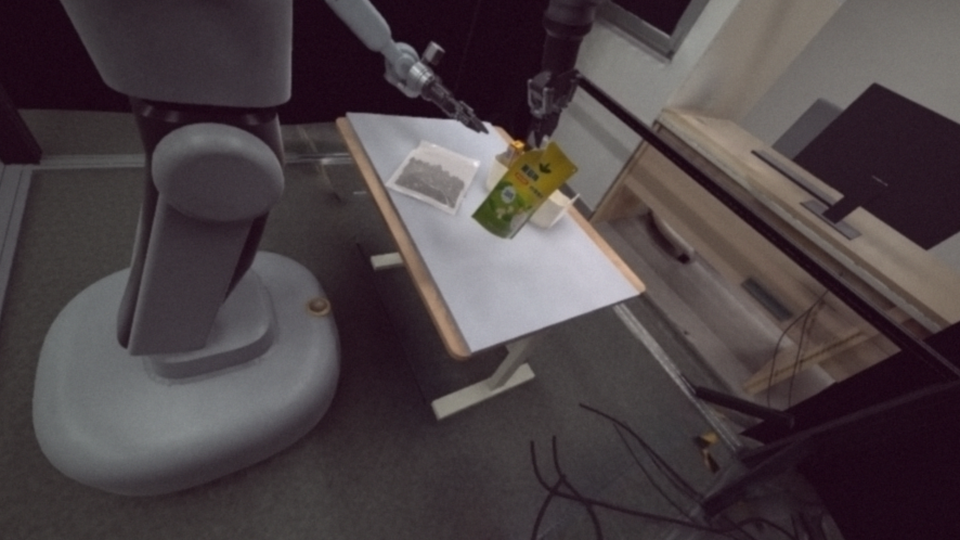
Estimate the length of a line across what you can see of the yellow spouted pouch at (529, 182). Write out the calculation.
Real size ≈ 20.7 cm
Edges: (485, 229), (561, 150)
Apparent size = sqrt((561 - 485)^2 + (229 - 150)^2) = 110 px
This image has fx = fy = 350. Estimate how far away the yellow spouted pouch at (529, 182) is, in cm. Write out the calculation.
Distance = focal length * real size / apparent size = 350 * 20.7 / 110 = 65.9 cm
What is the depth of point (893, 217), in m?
1.296
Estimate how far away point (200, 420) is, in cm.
71.2
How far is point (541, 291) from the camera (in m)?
0.779
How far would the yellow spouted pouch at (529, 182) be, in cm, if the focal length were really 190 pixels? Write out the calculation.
Distance = focal length * real size / apparent size = 190 * 20.7 / 110 = 35.8 cm
